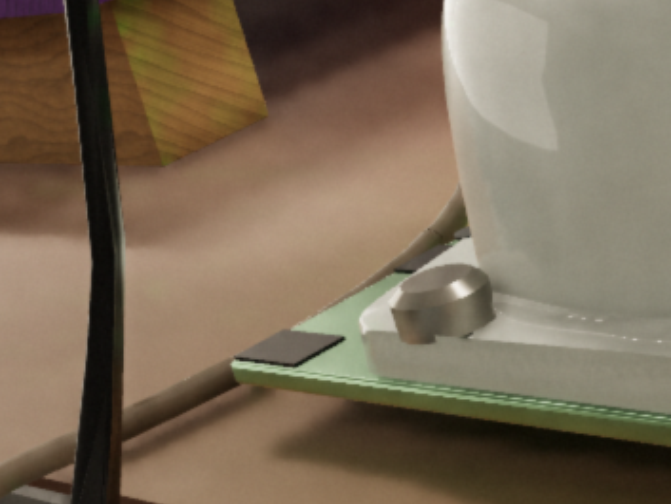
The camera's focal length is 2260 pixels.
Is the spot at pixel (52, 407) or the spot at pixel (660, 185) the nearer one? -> The spot at pixel (660, 185)
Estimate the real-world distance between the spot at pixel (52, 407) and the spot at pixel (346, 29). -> Approximately 32.1 centimeters
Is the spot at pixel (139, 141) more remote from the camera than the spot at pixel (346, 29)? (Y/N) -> N
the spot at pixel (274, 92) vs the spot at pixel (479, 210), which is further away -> The spot at pixel (274, 92)
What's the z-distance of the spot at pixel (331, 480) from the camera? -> Approximately 37.8 centimeters
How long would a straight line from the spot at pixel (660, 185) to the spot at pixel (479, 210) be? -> Approximately 4.6 centimeters
